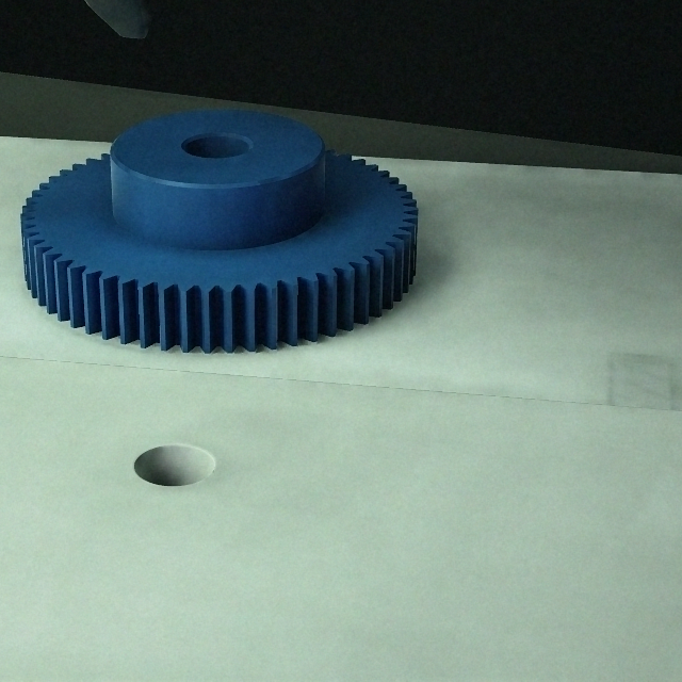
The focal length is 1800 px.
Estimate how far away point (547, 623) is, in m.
0.177
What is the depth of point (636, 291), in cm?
27.6
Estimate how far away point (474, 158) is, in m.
0.344
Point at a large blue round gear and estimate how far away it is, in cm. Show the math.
Location: (241, 254)
Edge pixels: (21, 231), (417, 231)
Apparent span = 417 − 21 = 396 px
True span ≈ 6.0 cm
Distance = focal length × true span / apparent span = 1800 × 6.0 / 396 = 27.3 cm
